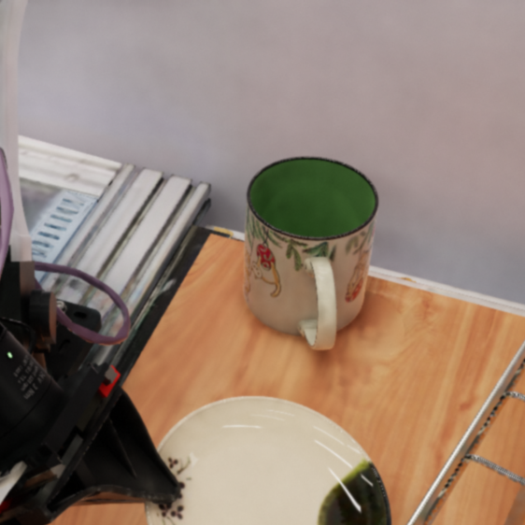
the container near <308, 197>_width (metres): 0.10
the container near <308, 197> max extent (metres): 0.15
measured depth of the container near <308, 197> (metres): 0.85
